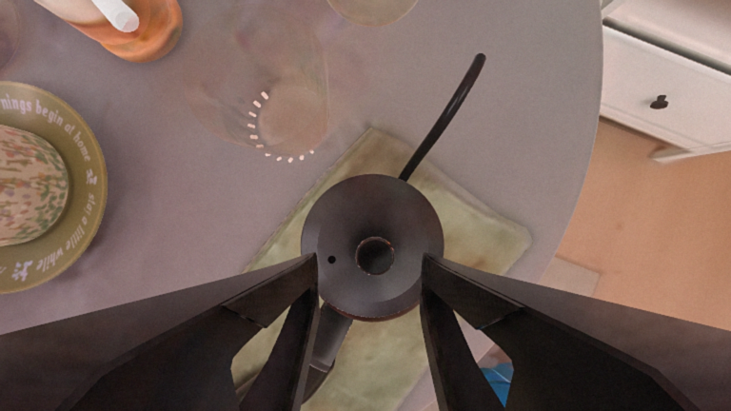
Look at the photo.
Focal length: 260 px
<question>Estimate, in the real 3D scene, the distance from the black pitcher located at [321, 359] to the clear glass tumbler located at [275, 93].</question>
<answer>~20.9 cm</answer>
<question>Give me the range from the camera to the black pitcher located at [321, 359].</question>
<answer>~13.4 cm</answer>
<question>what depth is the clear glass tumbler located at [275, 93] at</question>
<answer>~22.7 cm</answer>
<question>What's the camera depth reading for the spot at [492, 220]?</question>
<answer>~22.0 cm</answer>
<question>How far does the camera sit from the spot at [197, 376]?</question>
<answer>~3.3 cm</answer>
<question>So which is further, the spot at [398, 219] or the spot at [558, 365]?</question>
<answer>the spot at [398, 219]</answer>
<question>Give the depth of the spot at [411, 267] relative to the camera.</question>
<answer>~12.9 cm</answer>
